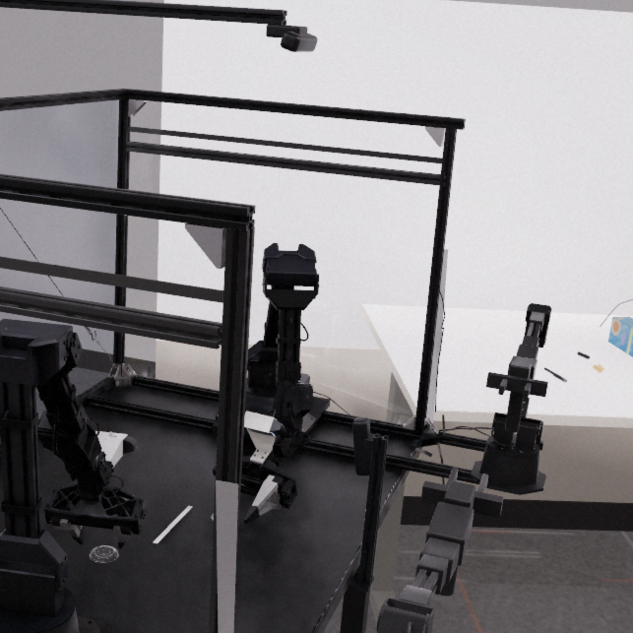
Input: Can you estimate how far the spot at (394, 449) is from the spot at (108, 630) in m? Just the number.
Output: 0.86
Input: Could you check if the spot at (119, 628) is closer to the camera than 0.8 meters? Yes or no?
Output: no
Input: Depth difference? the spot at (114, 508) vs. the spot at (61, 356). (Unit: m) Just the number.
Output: 0.34
